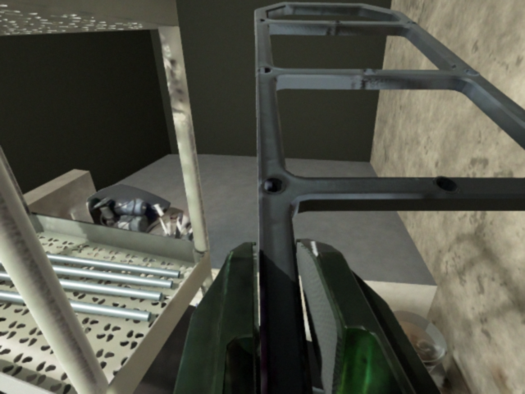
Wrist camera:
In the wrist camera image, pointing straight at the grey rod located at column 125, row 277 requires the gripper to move down.
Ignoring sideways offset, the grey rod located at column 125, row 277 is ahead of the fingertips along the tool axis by 16.2 cm.
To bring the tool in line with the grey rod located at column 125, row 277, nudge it left.
